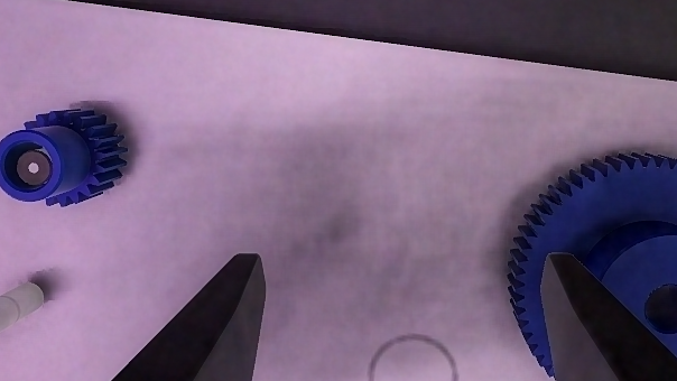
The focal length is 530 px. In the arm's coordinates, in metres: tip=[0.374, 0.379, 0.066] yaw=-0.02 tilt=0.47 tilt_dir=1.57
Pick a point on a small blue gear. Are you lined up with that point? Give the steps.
Small blue gear: pixel (85, 175)
Spot straight below the gripper: (403, 221)
Gap right in the picture ~ -0.073 m
Gap up in the picture ~ 0.014 m
Picture right, in the arm's axes = (cos(yaw), sin(yaw)) = (cos(-0.02), sin(-0.02)) = (1.000, -0.020)
Picture up, in the arm's axes = (-sin(yaw), cos(yaw)) = (0.020, 1.000)
Move = gap right * picture right + gap up * picture up = -0.073 * (1.000, -0.020) + 0.014 * (0.020, 1.000) = (-0.073, 0.015) m
Goal = tip + move = (0.374, 0.379) + (-0.073, 0.015) = (0.301, 0.394) m
Length of the move = sqrt((-0.073)**2 + 0.015**2) = 0.075 m
Lined up (within 0.02 m)? 0.075 >= 0.02, so no
